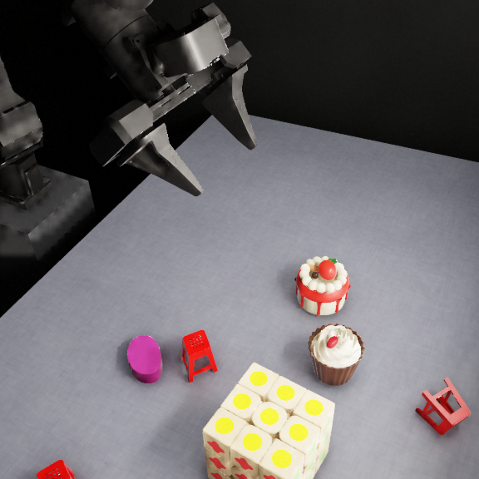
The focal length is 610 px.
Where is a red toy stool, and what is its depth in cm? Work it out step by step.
Pixel: (449, 416)
Edge pixels: (424, 419), (459, 395)
Size in pixels = sqrt((459 - 424)**2 + (419 - 395)**2) = 42 px
Real size ~ 4.4 cm
Depth = focal length * real size / size in pixels = 610 * 4.4 / 42 = 63.9 cm
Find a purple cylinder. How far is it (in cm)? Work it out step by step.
Pixel: (149, 359)
Edge pixels: (140, 336), (149, 383)
Size in pixels = sqrt((149 - 140)**2 + (383 - 336)**2) = 48 px
Real size ~ 5.7 cm
Depth = focal length * real size / size in pixels = 610 * 5.7 / 48 = 72.4 cm
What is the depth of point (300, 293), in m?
0.721
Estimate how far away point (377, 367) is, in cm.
67.4
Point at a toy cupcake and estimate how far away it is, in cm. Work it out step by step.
Pixel: (342, 357)
Edge pixels: (318, 379), (346, 327)
Size in pixels = sqrt((346 - 318)**2 + (379 - 327)**2) = 59 px
Real size ~ 6.5 cm
Depth = focal length * real size / size in pixels = 610 * 6.5 / 59 = 67.2 cm
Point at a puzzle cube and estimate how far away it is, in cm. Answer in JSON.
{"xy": [273, 442], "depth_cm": 51.8}
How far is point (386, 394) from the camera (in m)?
0.648
